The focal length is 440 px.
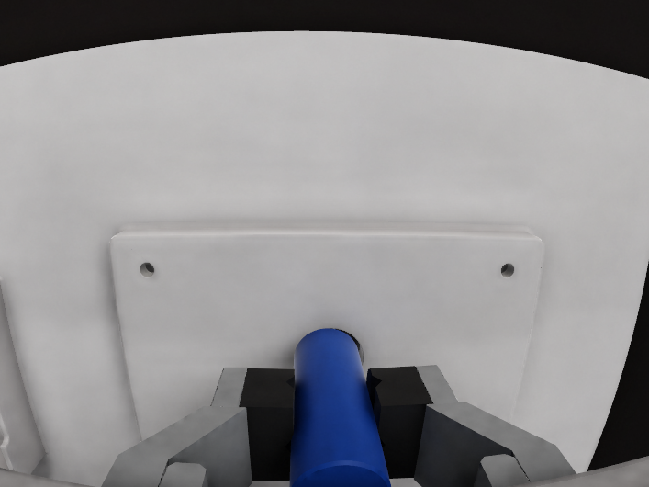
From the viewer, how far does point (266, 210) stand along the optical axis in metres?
0.109

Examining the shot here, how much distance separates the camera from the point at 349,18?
4.13 inches

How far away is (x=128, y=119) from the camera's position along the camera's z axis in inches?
4.01

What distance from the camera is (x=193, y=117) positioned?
0.337 ft

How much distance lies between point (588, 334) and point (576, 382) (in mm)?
18

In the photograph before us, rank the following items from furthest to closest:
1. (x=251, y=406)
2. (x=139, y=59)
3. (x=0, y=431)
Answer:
(x=0, y=431), (x=139, y=59), (x=251, y=406)

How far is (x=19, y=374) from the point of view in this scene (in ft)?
0.376

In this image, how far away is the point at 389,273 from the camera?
0.346 ft

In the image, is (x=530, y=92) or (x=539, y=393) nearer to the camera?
(x=530, y=92)

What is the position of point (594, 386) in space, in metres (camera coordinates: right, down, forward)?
(0.093, 0.047, 0.127)

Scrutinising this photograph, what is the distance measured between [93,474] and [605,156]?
19.4 centimetres

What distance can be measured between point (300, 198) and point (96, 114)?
2.27 inches

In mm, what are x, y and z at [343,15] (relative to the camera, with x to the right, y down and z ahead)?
(5, -59, 105)

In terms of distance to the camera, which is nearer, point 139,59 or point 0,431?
point 139,59

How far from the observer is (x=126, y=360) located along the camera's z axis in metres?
0.108

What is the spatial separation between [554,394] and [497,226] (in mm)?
62

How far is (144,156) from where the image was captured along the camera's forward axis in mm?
104

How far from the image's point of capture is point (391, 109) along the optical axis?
4.12 inches

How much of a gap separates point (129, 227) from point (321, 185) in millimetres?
51

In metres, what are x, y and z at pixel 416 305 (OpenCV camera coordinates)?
(0.023, 0.015, 0.108)

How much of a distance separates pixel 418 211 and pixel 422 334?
0.031 metres

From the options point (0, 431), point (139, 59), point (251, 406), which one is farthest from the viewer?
point (0, 431)
